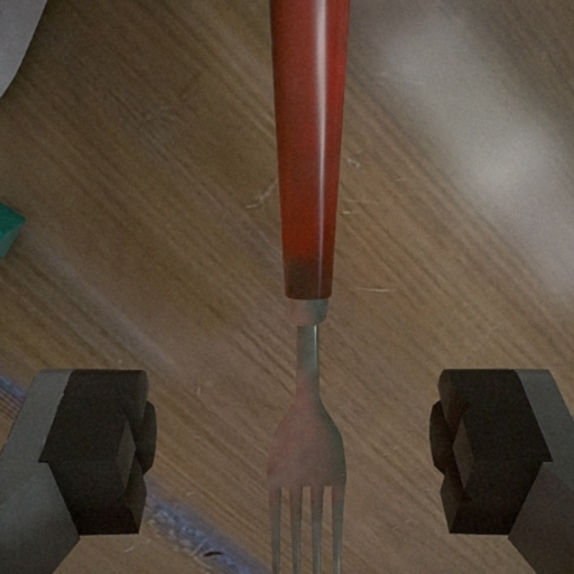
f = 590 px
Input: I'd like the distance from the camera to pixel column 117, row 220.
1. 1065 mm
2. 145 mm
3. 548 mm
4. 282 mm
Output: 4
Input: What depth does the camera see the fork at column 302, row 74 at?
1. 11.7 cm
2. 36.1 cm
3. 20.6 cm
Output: 1
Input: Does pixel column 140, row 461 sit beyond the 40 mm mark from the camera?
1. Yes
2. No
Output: 1
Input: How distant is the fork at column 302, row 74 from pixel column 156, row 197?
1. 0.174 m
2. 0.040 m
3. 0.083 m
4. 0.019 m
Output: 1
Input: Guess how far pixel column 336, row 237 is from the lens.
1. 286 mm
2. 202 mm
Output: 1
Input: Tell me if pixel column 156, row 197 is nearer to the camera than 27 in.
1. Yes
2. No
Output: 1
